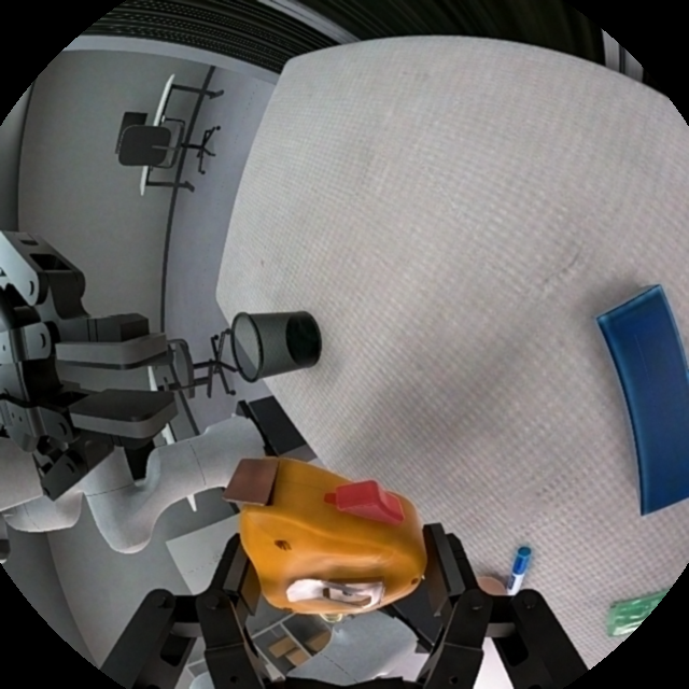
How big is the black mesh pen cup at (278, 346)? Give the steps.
Physical size ~ 12.3 cm
Edges: (231, 348), (321, 346)
Size in the image = sqrt((321 - 231)**2 + (348 - 346)**2) = 90 px
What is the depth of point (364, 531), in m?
0.072
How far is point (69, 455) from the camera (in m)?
0.063
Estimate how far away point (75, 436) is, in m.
0.062
